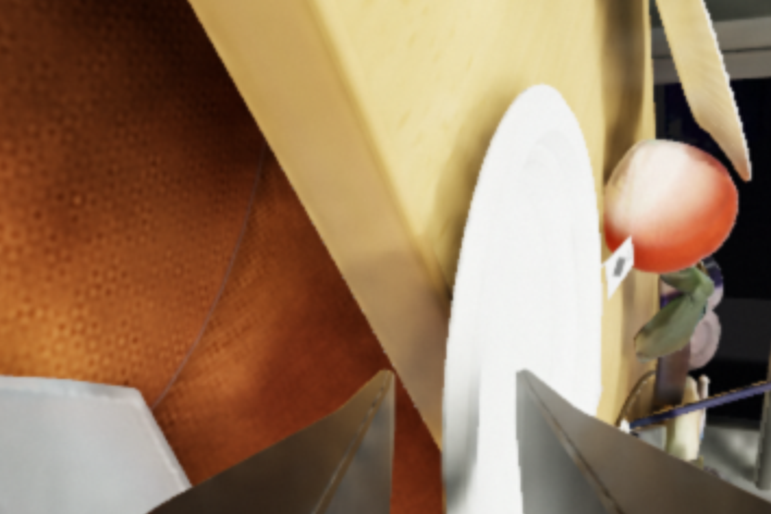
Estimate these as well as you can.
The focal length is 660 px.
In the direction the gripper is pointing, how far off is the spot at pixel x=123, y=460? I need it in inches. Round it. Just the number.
9

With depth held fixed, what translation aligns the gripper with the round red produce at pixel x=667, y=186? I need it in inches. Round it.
right 4, then up 2

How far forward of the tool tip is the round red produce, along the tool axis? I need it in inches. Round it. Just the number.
8

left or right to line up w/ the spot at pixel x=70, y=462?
left

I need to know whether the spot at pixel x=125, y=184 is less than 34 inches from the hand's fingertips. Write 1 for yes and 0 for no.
1

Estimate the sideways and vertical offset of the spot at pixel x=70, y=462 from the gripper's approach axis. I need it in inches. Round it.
left 8, then down 4

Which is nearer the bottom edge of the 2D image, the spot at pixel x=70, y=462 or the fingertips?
the spot at pixel x=70, y=462

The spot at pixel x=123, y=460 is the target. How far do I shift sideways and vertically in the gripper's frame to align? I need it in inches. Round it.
left 7, then down 4

